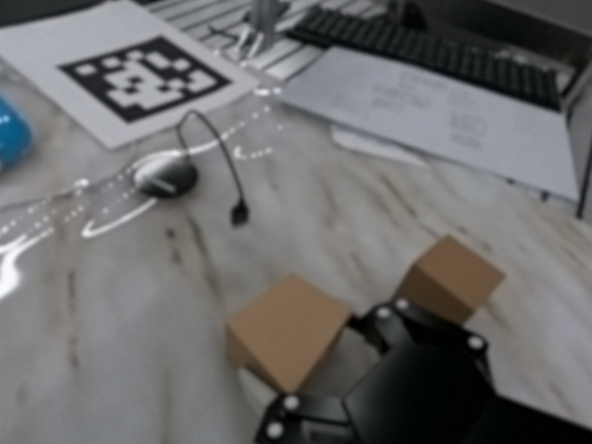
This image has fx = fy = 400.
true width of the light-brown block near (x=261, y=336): 6cm
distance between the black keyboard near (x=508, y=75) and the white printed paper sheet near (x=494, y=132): 18cm
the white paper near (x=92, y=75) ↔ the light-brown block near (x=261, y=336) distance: 43cm
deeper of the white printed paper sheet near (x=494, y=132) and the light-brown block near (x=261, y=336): the white printed paper sheet
